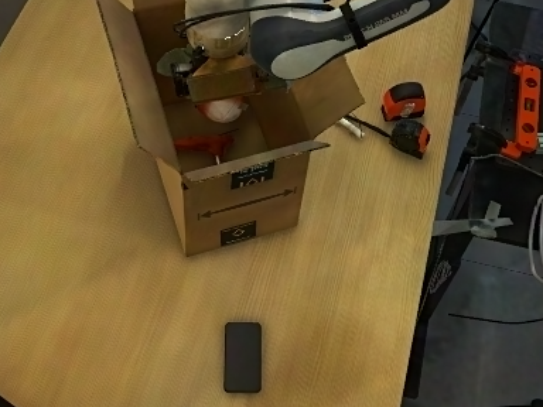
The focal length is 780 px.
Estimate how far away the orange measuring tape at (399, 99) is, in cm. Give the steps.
Actual size: about 8.1 cm
Edges: (383, 103), (425, 98)
Size in pixels = sqrt((425 - 383)^2 + (103 - 98)^2) = 42 px
Depth = focal length * actual size / size in pixels = 780 * 8.1 / 42 = 150.4 cm
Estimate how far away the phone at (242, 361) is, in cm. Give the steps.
Actual size: about 11.7 cm
Edges: (242, 322), (242, 392)
Size in pixels = 392 - 322 = 70 px
Depth = focal length * actual size / size in pixels = 780 * 11.7 / 70 = 130.4 cm
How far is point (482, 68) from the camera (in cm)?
162.2
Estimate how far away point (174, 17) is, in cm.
132.2
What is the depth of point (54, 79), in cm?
152.9
